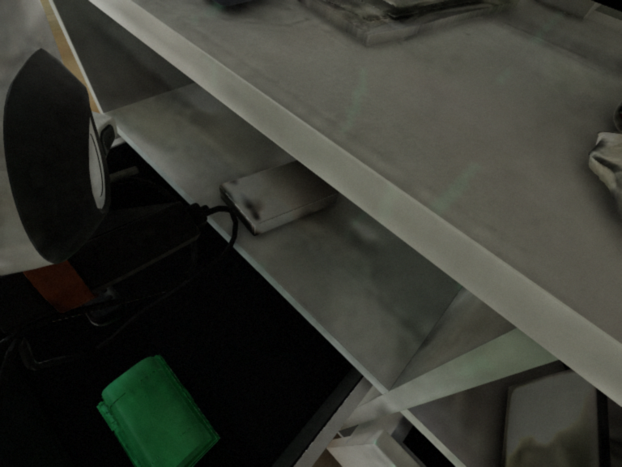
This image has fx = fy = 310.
Question: How much distance separates the camera from the green box seen at (142, 404), in inches?
Answer: It's 14.4 in away.

Question: Please compare the point at (492, 164) and the point at (445, 5) and say which is nearer to the camera.
Answer: The point at (492, 164) is the nearer one.

Question: Of the point at (462, 323) and the point at (117, 198), which is a longer way from the camera?
Answer: The point at (117, 198) is deeper.

Question: Say which is more distant from the camera: the point at (434, 382) or the point at (46, 207).
Answer: I think the point at (434, 382).

Question: what is distance of the point at (147, 240) to the camera
(in inches)
Answer: About 10.0 in from the camera.

